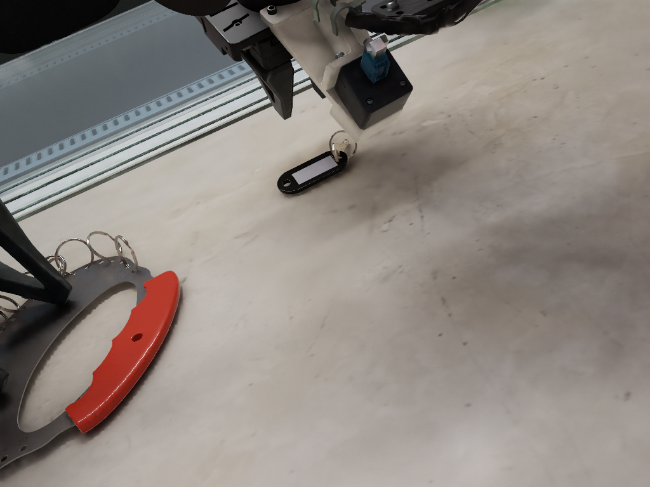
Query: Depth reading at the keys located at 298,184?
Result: roughly 18.4 inches
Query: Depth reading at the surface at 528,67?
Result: roughly 20.2 inches
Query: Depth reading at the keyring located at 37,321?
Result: roughly 16.9 inches
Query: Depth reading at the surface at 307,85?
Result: roughly 24.4 inches
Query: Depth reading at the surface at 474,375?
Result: roughly 11.7 inches
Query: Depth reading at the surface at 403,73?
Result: roughly 15.1 inches
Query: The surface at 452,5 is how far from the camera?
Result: roughly 13.9 inches
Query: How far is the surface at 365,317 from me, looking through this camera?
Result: roughly 13.7 inches
